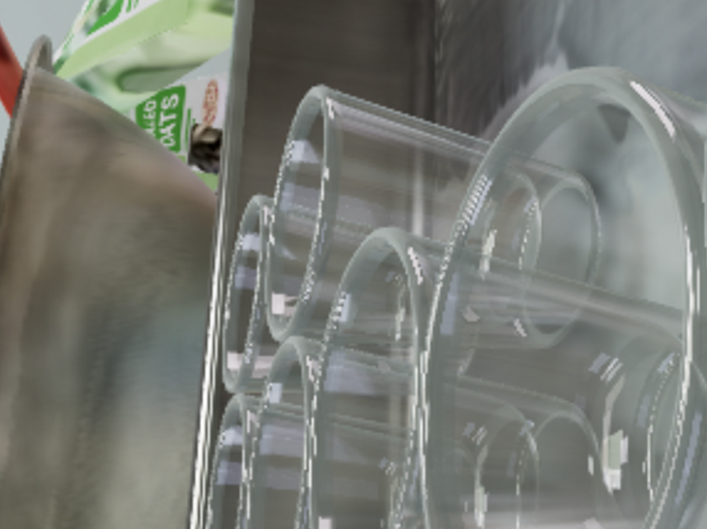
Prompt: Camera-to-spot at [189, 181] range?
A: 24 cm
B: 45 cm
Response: B: 45 cm

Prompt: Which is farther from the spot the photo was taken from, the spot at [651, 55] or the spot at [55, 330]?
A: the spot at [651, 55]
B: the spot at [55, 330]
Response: B: the spot at [55, 330]

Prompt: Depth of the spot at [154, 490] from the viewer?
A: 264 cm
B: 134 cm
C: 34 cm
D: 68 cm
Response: C: 34 cm

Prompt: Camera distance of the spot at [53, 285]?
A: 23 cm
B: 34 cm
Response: B: 34 cm

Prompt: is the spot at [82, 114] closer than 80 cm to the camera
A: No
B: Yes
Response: B: Yes

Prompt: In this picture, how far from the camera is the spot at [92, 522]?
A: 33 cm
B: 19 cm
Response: A: 33 cm

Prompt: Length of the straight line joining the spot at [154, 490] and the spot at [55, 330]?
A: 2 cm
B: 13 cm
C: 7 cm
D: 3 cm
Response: C: 7 cm

